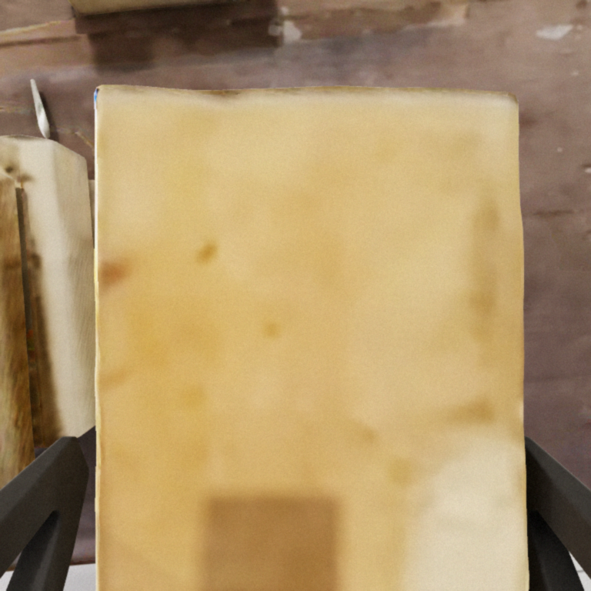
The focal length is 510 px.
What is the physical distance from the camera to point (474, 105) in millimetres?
95

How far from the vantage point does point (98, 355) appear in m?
0.097

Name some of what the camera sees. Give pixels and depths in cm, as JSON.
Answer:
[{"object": "thin off-white stick", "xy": [39, 111], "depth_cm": 27.4}]

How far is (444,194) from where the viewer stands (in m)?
0.095

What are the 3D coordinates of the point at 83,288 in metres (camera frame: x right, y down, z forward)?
(-0.091, -0.003, 0.221)

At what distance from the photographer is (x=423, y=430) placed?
0.097 meters

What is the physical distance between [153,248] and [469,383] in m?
0.065

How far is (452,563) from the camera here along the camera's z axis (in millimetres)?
98

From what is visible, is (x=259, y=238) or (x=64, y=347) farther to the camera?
(x=64, y=347)

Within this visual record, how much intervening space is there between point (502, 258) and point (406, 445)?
39 mm

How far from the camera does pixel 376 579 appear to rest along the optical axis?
0.098 meters

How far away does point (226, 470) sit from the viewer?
0.098m

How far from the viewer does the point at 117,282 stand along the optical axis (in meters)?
0.096

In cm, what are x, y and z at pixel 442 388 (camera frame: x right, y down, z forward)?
(2.8, 1.7, 9.7)

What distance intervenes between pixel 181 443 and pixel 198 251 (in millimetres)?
37

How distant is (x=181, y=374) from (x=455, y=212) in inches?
2.35
